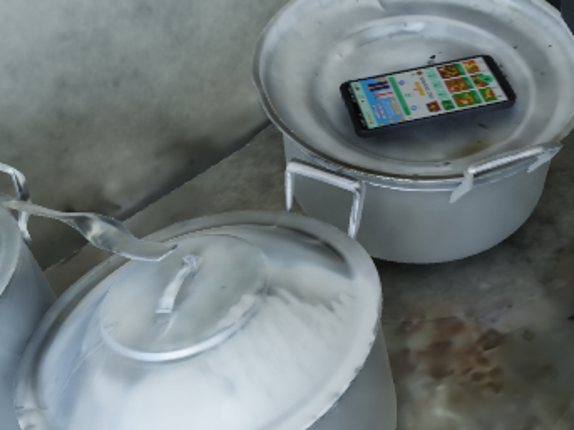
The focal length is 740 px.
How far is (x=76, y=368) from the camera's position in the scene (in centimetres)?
51.4

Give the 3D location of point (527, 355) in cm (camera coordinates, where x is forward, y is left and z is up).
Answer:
(63.9, -21.3, -12.4)

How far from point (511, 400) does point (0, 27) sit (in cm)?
68.2

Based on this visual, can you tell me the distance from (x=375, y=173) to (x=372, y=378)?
7.33 inches

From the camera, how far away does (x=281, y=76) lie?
754mm

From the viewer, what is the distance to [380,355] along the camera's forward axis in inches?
20.98

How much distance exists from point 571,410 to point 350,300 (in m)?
0.219

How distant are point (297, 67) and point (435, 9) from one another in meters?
0.184

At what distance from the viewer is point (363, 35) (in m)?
0.813

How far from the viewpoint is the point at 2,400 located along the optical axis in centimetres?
56.2

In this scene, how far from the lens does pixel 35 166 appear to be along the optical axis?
0.949 meters

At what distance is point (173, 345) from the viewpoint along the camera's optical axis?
0.483 m

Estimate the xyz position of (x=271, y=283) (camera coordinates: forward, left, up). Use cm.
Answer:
(51.6, 1.0, -4.8)

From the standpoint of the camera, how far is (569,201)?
2.573ft

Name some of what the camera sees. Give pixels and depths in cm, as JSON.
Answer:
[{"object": "silver domed cookware", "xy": [205, 362], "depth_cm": 47.6}, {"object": "black smartphone", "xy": [377, 109], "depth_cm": 72.8}]
